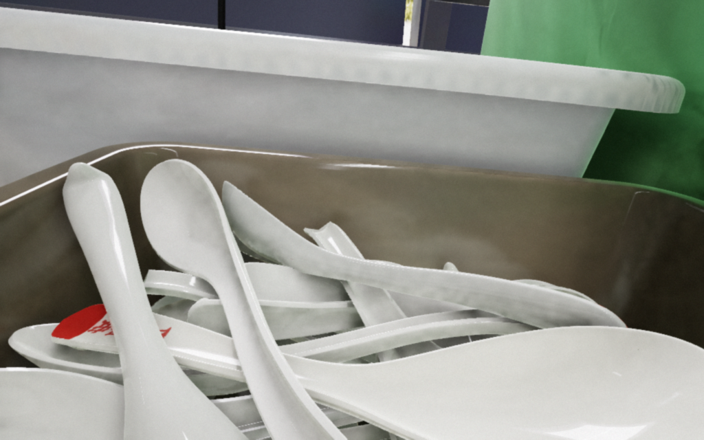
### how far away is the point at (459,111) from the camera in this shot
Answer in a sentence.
The depth is 24.4 cm.

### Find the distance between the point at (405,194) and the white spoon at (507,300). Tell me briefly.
Approximately 12.3 cm.

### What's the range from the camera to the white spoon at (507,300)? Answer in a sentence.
It's roughly 12.2 cm from the lens.

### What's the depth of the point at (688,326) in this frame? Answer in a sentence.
It's 20.5 cm away.

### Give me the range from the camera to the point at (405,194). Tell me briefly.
Roughly 23.9 cm from the viewpoint.

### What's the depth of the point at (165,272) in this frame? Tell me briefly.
Roughly 16.5 cm from the viewpoint.

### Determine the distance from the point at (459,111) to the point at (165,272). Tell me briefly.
roughly 17.0 cm

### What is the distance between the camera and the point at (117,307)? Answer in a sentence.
I'd estimate 12.5 cm.

